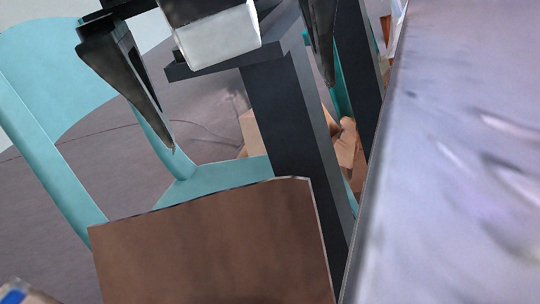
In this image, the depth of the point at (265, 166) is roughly 107.2cm.
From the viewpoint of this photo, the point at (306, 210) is 45.5cm away.
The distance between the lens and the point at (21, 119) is 81.7cm.
